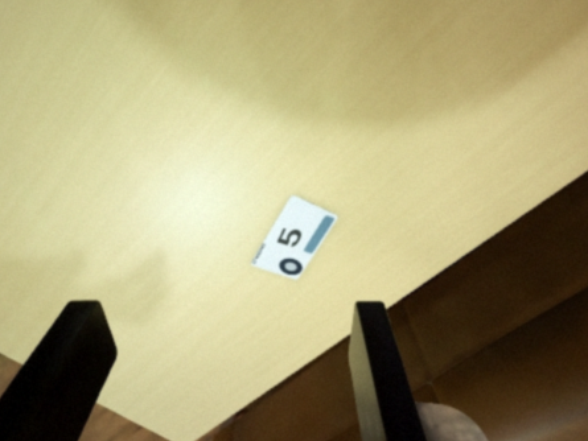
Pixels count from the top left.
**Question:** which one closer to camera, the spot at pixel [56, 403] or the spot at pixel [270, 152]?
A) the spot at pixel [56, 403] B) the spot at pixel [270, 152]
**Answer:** A) the spot at pixel [56, 403]

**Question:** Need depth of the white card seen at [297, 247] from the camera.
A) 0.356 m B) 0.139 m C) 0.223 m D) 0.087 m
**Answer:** A) 0.356 m

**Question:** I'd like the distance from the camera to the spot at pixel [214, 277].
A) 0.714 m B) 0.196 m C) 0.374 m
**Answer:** C) 0.374 m

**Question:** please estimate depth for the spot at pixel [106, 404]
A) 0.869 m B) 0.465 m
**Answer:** B) 0.465 m

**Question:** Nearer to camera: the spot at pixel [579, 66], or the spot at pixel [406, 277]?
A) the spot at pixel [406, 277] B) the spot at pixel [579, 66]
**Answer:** B) the spot at pixel [579, 66]

